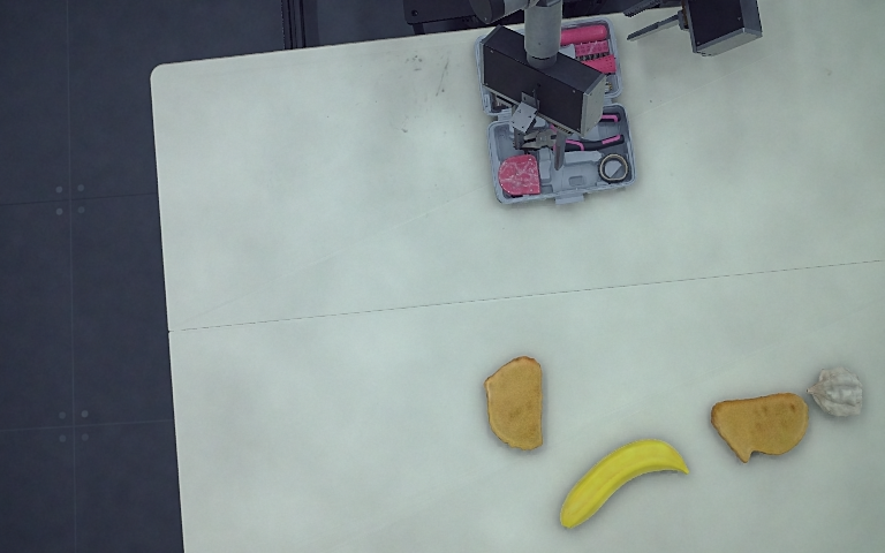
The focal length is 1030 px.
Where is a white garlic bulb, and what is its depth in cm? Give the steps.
Pixel: (833, 383)
Edges: (834, 368), (834, 415)
Span in pixels = 415 − 368 = 47 px
Actual span ≈ 6.3 cm
Distance = focal length × actual span / span in pixels = 1030 × 6.3 / 47 = 138.1 cm
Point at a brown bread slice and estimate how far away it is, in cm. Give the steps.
Pixel: (505, 408)
Edges: (511, 360), (515, 447)
Span in pixels = √((515 − 511)² + (447 − 360)²) = 87 px
Actual span ≈ 11.9 cm
Distance = focal length × actual span / span in pixels = 1030 × 11.9 / 87 = 140.9 cm
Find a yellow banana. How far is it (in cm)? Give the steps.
Pixel: (633, 455)
Edges: (563, 502), (675, 450)
Span in pixels = √((675 − 563)² + (502 − 450)²) = 123 px
Actual span ≈ 16.5 cm
Distance = focal length × actual span / span in pixels = 1030 × 16.5 / 123 = 138.2 cm
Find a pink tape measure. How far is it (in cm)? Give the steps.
Pixel: (515, 167)
Edges: (515, 155), (521, 196)
Span in pixels = √((521 − 515)² + (196 − 155)²) = 41 px
Actual span ≈ 5.9 cm
Distance = focal length × actual span / span in pixels = 1030 × 5.9 / 41 = 148.2 cm
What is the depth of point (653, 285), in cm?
143.7
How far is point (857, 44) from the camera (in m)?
1.457
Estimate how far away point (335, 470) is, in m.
1.438
